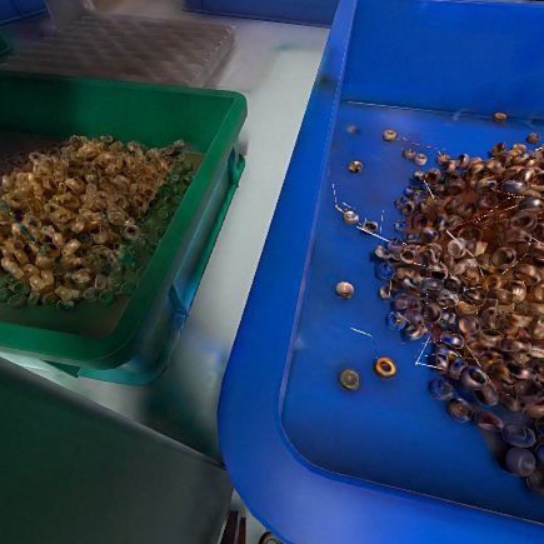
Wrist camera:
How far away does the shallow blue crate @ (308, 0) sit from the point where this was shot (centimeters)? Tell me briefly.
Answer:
Looks like 53.9 cm.
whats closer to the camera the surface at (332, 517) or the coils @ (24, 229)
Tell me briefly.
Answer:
I'd say the surface at (332, 517).
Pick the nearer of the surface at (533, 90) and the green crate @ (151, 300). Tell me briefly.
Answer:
It looks like the green crate @ (151, 300) is nearer.
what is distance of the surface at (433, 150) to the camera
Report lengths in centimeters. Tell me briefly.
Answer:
31.4 cm.
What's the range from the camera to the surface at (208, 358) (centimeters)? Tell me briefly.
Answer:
The camera is 17.3 cm from the surface at (208, 358).
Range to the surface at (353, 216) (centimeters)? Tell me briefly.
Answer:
24.3 cm, roughly.
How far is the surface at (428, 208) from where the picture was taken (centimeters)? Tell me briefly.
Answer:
Roughly 22.8 cm from the viewpoint.
